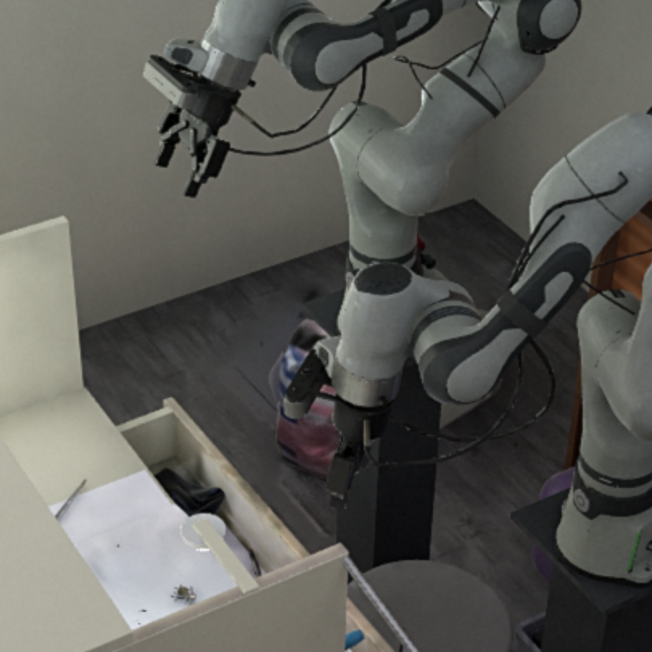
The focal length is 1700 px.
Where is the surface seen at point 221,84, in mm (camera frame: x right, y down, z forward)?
(-152, -350, 2454)

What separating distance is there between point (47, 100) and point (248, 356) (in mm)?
808

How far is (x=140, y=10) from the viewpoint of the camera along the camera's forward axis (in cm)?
382.4

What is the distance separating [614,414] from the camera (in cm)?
233.4

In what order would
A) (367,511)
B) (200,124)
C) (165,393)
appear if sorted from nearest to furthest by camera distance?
1. (200,124)
2. (367,511)
3. (165,393)

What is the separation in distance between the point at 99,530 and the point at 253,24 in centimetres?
77.7

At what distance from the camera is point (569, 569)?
2.459 meters

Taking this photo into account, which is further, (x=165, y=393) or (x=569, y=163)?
(x=165, y=393)

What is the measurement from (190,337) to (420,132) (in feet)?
5.577

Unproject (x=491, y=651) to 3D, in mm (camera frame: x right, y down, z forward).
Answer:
(275, 539, 2813)

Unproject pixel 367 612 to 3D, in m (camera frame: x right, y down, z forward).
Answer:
(0.071, 0.486, 2.874)

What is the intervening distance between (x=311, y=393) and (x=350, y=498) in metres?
1.009

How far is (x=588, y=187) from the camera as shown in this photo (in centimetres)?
203.8

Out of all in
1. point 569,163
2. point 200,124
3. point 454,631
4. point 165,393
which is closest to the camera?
point 569,163

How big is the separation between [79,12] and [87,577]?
204.9cm

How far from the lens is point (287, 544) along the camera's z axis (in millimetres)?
2620

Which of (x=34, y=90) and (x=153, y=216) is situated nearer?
(x=34, y=90)

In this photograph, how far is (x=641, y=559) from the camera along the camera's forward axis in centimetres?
243.9

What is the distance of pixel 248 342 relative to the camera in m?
4.209

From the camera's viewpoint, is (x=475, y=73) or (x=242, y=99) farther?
(x=242, y=99)

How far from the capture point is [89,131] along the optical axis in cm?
392.7

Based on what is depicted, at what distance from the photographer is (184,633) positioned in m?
1.947

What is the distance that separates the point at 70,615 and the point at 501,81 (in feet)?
3.844
